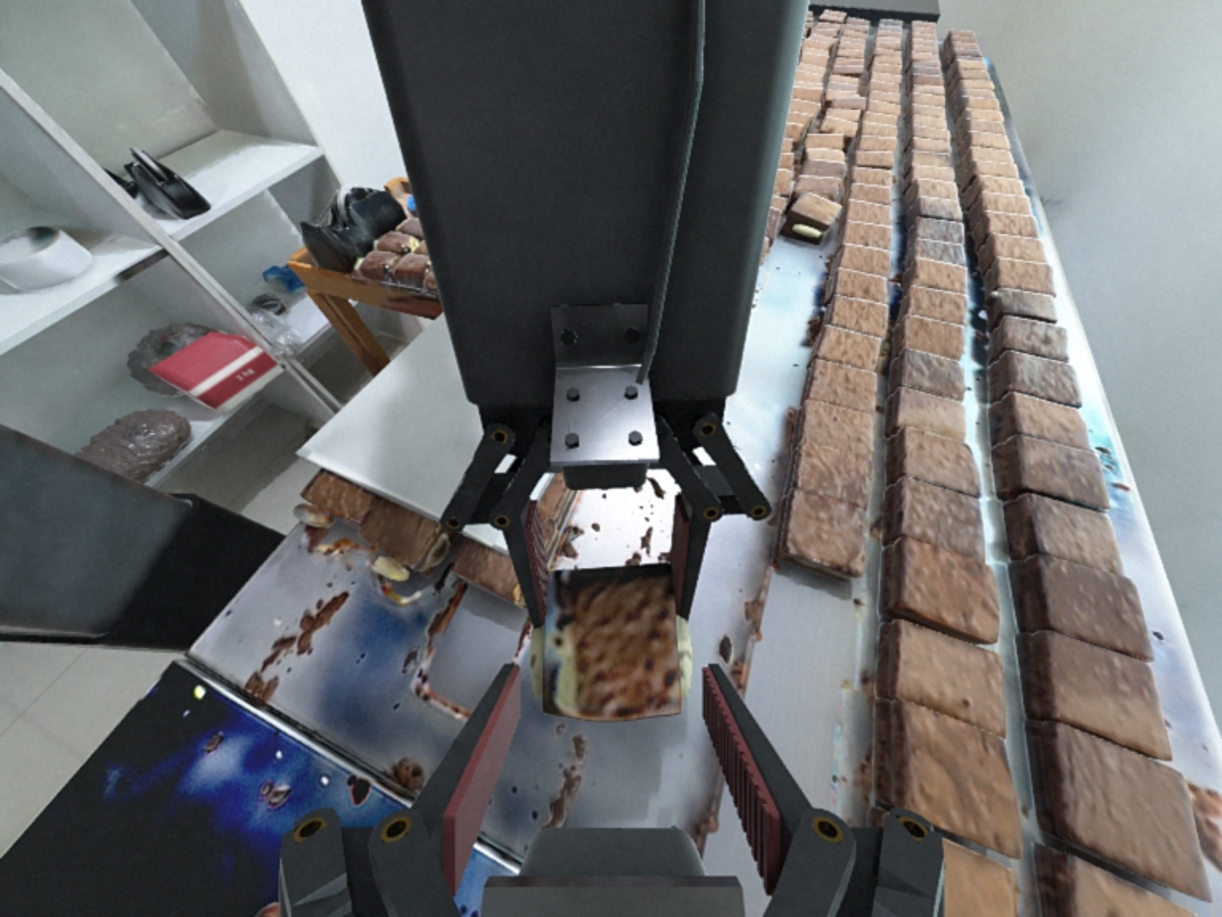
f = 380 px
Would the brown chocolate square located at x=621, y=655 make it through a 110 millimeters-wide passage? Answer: Yes
